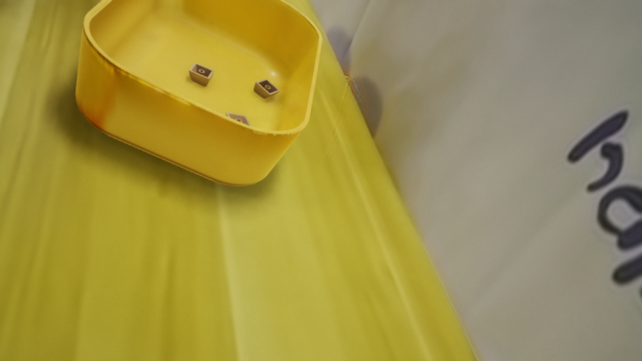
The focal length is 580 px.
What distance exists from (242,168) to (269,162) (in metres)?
0.02

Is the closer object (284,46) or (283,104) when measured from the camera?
(283,104)

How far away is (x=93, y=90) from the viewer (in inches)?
14.14

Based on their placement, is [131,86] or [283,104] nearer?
[131,86]

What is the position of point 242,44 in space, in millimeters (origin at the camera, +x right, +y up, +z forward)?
(-77, 133, 565)

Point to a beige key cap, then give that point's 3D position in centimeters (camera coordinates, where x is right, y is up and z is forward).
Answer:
[195, 73], at (-10.3, 8.8, 47.2)

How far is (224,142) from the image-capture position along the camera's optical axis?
36.6cm

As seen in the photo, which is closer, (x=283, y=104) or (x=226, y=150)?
(x=226, y=150)

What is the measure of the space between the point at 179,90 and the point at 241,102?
0.181 ft

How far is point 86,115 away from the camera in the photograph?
37.5cm

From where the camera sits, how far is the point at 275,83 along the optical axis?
0.55 m

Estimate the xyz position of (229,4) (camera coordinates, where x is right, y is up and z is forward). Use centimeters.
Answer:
(-8.8, 16.8, 55.0)

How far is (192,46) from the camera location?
0.52 metres

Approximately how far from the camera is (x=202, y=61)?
511mm

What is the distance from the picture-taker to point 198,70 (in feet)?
1.57

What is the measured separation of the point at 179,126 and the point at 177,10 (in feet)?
0.75

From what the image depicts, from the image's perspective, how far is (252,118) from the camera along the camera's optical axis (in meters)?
0.48

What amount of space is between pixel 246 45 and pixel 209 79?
101 mm
